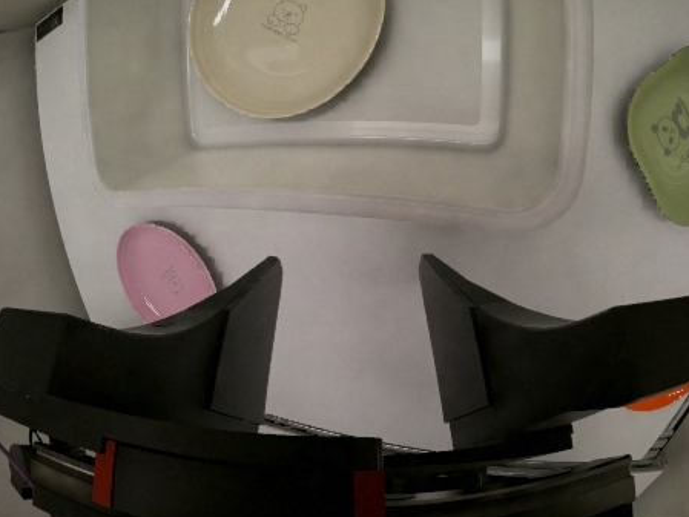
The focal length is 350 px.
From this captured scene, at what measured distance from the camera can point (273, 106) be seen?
0.307m

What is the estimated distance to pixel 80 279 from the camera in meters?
0.587

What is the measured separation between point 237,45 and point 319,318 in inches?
12.58

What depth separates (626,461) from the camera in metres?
0.028

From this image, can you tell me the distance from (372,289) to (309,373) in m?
0.173

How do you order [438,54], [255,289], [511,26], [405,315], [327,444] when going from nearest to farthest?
[327,444]
[255,289]
[511,26]
[438,54]
[405,315]

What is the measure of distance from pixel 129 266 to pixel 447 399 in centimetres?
52.4

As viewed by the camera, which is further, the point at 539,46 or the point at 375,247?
the point at 375,247

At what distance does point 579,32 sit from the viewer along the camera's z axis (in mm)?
126

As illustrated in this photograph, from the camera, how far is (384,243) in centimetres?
35.3

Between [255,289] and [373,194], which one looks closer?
[255,289]

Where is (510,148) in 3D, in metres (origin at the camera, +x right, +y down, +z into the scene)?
(0.128, -0.086, 0.246)

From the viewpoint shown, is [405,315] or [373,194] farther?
[405,315]

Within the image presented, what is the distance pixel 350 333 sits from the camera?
41.6cm

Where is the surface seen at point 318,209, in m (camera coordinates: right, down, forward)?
(-0.016, -0.030, 0.216)

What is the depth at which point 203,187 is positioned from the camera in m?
0.238

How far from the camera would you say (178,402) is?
6.5cm

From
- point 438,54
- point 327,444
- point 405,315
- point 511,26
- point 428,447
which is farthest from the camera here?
point 428,447

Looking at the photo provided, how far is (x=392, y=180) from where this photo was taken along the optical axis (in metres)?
0.222

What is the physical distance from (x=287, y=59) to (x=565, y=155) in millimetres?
257

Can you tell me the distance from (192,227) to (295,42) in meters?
0.259

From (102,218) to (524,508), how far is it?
24.50 inches

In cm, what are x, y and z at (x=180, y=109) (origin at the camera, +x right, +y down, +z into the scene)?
(-18.3, -16.4, 34.0)
